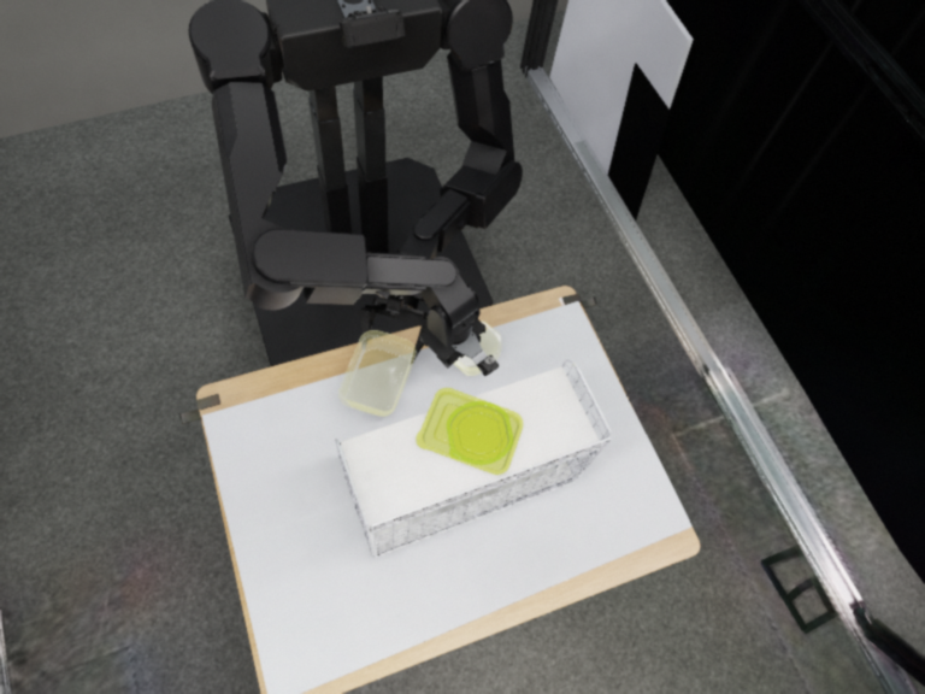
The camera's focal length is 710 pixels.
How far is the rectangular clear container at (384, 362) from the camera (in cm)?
130.2
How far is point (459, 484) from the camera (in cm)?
108.1
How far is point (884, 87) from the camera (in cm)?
131.6
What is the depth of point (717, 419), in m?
2.095
